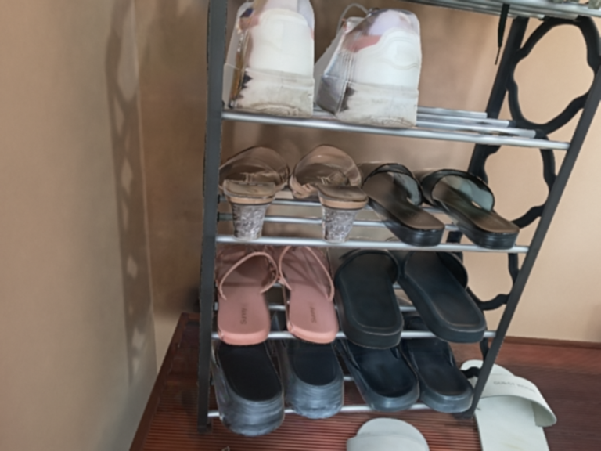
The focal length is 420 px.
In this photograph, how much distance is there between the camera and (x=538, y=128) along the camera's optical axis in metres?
0.566

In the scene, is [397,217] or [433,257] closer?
[397,217]

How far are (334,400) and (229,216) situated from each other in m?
0.306

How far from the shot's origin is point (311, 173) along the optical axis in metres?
0.639

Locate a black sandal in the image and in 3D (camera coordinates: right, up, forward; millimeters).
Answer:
(487, 228), at (243, -4, 547)

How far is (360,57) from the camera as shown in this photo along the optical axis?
42.0cm

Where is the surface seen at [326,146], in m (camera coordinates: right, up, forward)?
(0.034, 0.104, 0.554)

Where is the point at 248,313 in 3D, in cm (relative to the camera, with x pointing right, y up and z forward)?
(-7.0, -11.8, 56.5)

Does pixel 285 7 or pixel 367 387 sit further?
pixel 367 387

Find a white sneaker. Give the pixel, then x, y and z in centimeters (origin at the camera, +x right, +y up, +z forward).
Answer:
[371,90], at (7.0, 13.4, 41.8)

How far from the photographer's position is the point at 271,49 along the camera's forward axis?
391mm

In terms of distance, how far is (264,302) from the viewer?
59.1cm

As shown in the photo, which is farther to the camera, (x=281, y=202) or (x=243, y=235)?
(x=281, y=202)

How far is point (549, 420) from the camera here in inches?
27.34

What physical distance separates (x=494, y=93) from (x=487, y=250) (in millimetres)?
258

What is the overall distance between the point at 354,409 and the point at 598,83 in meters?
0.533

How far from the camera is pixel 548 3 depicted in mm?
428

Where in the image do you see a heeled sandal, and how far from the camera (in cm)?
(335, 163), 59.4 cm

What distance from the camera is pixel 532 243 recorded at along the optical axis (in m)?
0.555

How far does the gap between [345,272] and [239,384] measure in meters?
0.236
